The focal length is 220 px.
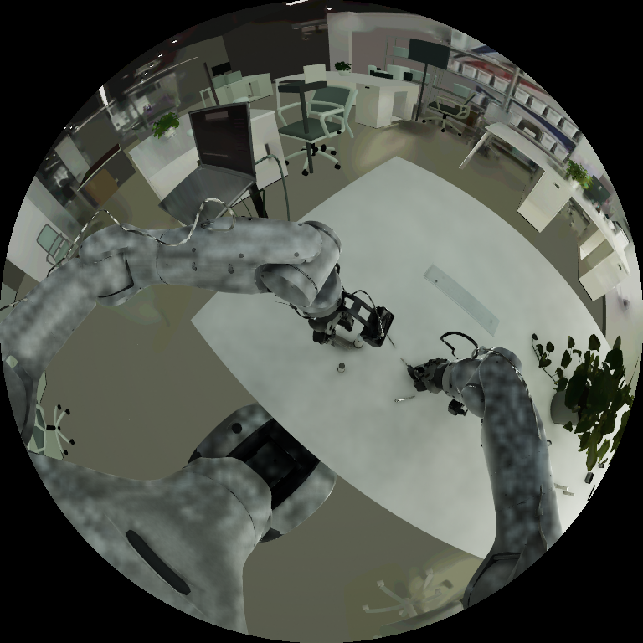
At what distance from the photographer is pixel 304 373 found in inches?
21.27

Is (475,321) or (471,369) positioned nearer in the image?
(471,369)

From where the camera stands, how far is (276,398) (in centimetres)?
52.3

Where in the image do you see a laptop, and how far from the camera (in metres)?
(210,178), 0.603 metres

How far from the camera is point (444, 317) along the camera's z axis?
56.5 cm

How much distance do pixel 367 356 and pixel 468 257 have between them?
50.9 centimetres

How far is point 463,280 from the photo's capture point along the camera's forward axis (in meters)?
0.603

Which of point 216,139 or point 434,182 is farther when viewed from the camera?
point 434,182

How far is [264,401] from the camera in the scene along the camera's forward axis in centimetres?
52.1

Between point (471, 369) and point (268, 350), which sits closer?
point (471, 369)

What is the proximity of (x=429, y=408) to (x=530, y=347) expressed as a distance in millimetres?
446

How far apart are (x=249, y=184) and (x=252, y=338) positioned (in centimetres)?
46.2

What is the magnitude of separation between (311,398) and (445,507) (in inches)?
19.61

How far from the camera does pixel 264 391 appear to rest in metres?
0.530

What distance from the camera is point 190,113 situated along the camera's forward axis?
43.8 centimetres

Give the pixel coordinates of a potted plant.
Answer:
(560, 395)

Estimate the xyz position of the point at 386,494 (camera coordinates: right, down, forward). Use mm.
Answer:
(161, 430, 418)

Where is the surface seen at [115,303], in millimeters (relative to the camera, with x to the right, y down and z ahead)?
(-314, -28, 235)

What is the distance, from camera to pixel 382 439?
0.472 m
